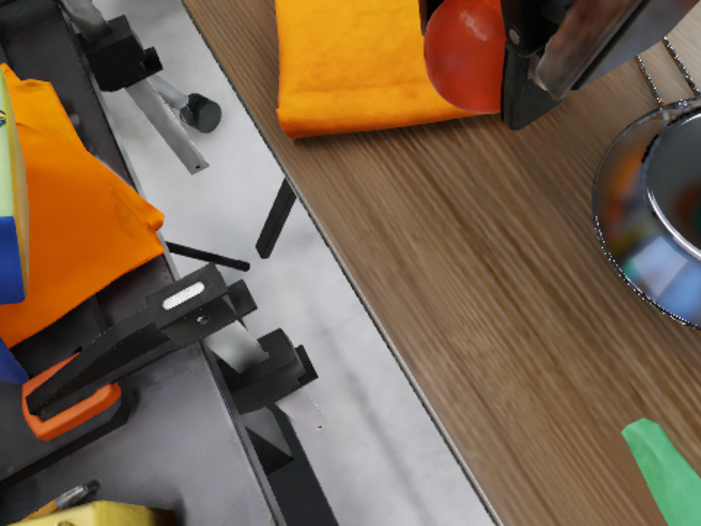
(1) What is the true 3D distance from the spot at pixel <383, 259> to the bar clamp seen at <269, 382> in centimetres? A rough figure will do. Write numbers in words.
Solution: Ten centimetres
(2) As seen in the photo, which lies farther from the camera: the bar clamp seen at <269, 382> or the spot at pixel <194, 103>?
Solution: The spot at pixel <194, 103>
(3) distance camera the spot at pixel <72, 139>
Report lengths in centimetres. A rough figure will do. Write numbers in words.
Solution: Thirty-seven centimetres
